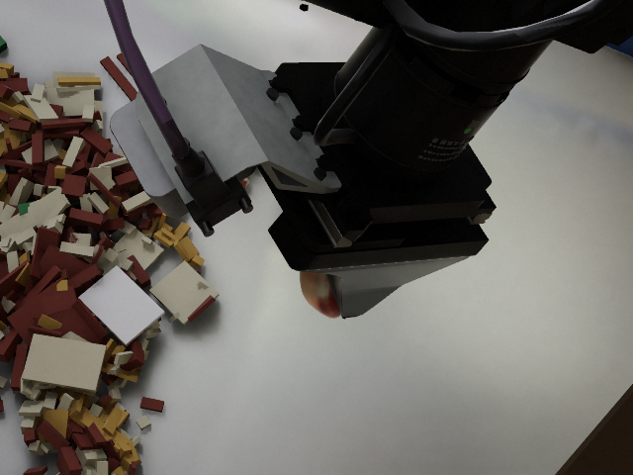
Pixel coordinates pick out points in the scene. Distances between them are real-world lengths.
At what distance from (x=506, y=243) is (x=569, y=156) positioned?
58 millimetres

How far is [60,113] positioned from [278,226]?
278mm

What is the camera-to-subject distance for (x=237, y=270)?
108.5 centimetres

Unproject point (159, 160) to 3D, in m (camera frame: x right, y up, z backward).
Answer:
(-0.058, 0.028, -0.833)

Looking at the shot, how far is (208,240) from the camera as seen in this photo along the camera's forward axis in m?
1.092

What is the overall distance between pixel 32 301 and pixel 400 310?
0.571 ft

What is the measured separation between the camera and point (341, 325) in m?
1.071

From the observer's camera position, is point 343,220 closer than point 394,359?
Yes

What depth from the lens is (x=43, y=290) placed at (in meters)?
1.060

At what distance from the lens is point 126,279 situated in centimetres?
106.5

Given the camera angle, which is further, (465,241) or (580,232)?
(580,232)

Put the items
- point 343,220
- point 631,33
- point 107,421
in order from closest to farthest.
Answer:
point 631,33 → point 343,220 → point 107,421

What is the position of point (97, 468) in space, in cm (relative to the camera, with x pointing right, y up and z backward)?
(-10.0, -10.5, -102.6)

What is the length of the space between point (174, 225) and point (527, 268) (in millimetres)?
172

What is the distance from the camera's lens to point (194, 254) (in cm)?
108.4

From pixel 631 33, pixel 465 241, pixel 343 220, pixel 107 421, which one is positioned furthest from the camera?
pixel 107 421

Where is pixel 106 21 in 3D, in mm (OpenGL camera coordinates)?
(-107, 110, -1151)

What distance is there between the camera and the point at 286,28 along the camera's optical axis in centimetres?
114.8

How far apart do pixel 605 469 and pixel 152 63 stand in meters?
0.556

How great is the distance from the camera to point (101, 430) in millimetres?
1036

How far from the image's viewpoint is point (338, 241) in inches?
33.47

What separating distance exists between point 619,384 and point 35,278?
27.9 centimetres

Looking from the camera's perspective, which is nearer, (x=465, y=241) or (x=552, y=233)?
(x=465, y=241)
